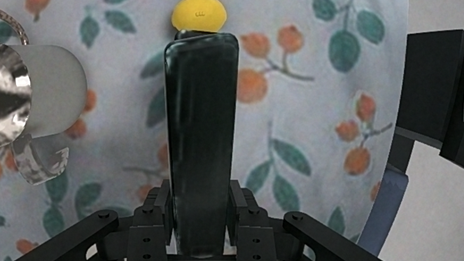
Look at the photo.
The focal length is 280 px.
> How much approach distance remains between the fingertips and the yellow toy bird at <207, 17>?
around 0.036 meters
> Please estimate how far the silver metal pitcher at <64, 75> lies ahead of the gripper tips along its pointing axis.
around 0.035 meters
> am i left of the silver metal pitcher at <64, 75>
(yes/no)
no
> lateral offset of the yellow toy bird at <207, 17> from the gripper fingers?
0.005 meters right
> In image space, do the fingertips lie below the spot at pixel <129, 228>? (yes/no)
no
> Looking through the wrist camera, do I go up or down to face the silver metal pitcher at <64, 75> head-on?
up
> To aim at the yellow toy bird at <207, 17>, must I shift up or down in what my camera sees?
up
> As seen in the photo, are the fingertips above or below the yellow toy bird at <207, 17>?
below
